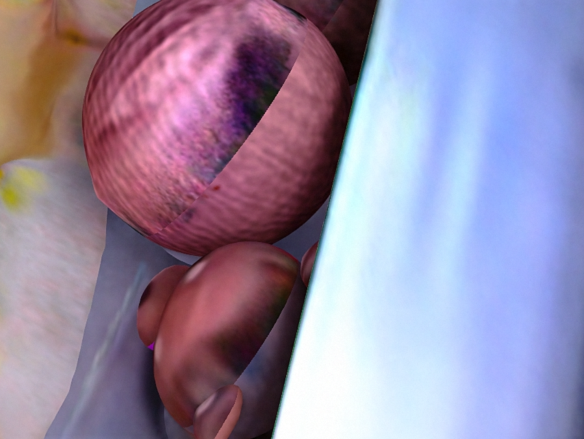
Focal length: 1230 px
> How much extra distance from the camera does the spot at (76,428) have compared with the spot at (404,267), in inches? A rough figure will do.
The spot at (76,428) is 3 inches farther back.
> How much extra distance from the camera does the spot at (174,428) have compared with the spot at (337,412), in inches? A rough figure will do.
The spot at (174,428) is 3 inches farther back.
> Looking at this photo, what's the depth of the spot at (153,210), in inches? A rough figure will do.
Maybe 13 inches.
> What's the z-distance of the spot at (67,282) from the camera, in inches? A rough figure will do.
I'd say 15 inches.
